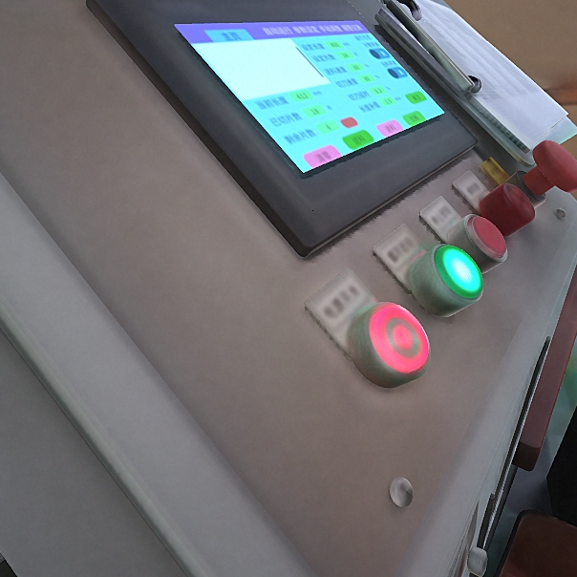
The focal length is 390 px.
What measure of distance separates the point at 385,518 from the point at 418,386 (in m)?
0.050

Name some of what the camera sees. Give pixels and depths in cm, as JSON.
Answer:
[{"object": "plain red button", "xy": [488, 233], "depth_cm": 19.8}, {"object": "touchscreen", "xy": [316, 70], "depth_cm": 21.0}, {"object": "lit pink button", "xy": [397, 332], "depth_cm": 13.6}, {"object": "clipboard", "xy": [481, 67], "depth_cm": 37.3}, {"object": "green push button", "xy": [446, 262], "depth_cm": 16.3}, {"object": "red emergency stop", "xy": [553, 164], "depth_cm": 23.8}]

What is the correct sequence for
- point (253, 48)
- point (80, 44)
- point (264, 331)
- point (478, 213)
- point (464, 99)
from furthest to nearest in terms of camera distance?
point (464, 99)
point (478, 213)
point (253, 48)
point (80, 44)
point (264, 331)

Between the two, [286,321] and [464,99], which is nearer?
[286,321]

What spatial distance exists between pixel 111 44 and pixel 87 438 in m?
0.154

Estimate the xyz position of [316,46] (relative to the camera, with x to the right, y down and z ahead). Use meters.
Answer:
(0.016, -0.138, 0.223)

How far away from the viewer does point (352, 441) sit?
0.408 feet

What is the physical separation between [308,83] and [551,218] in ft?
0.691

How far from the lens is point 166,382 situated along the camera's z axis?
4.23 inches

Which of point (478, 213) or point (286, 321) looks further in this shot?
point (478, 213)

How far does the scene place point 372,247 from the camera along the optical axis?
0.176 meters

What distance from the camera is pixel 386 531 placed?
0.376 ft

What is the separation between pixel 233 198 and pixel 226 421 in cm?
8.5

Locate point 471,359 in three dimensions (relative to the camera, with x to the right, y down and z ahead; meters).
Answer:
(0.081, 0.032, 0.170)

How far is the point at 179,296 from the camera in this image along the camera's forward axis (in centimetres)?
12.2

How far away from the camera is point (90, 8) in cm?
16.6

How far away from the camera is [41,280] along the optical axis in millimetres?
106

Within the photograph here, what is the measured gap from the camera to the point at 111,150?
13.7 centimetres
